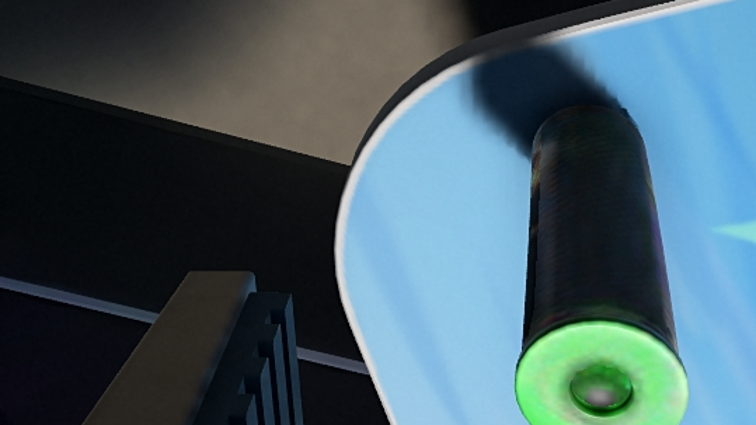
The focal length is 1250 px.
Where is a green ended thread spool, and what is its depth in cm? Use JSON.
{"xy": [594, 370], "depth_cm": 14.8}
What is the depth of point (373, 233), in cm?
21.7
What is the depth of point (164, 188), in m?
0.679
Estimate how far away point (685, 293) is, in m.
0.221
